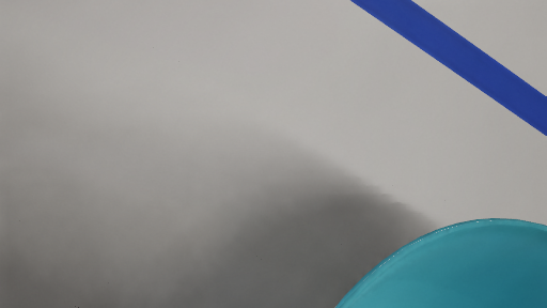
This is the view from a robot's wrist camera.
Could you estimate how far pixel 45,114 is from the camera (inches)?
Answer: It's about 8.0 in away.
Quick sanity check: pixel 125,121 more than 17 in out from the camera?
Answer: No.
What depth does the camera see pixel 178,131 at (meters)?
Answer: Looks like 0.223 m.
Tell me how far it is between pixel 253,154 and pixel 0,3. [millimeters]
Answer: Best guess: 102 mm.
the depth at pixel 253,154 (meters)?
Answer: Around 0.235 m.
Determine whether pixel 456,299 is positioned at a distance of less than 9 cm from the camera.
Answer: No.
